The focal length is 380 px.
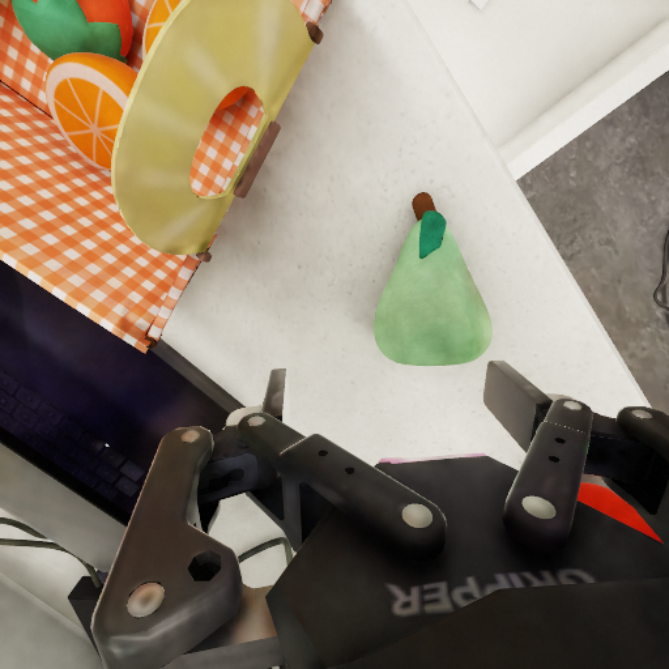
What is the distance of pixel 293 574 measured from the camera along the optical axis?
0.235ft

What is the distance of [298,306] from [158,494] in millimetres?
172

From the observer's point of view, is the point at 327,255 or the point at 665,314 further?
the point at 665,314

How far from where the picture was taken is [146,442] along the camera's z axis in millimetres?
286

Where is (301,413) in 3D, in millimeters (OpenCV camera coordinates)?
(-25, 59, 282)

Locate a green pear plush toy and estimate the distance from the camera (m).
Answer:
(450, 323), 0.187 m

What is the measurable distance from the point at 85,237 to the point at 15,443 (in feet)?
0.338

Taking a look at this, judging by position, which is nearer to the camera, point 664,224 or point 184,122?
point 184,122

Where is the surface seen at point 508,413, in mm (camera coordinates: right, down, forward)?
(68, 31, 147)

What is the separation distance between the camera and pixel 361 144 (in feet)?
0.679

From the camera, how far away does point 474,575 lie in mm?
70

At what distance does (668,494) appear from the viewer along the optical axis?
10.1cm

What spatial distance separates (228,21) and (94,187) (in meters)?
0.146

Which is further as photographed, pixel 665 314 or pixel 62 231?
pixel 665 314

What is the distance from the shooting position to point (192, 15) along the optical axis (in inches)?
3.41

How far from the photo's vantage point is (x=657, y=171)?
0.947 metres

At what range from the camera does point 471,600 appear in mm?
66

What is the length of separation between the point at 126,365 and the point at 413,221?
213 mm
